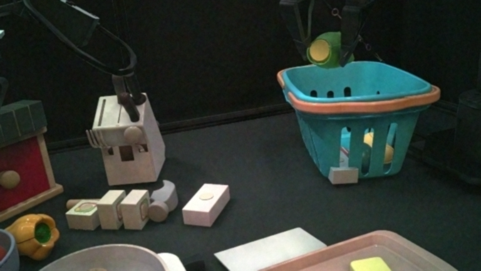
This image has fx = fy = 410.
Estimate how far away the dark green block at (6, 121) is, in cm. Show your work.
Real size ≈ 3.9 cm
Edges: (3, 109), (11, 139)
Size in pixels = √((11 - 3)² + (139 - 109)²) = 31 px
Depth = focal length × real size / size in pixels = 410 × 3.9 / 31 = 51.6 cm
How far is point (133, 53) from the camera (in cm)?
34.6
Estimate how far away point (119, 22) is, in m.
0.761
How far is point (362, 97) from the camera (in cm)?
50.8
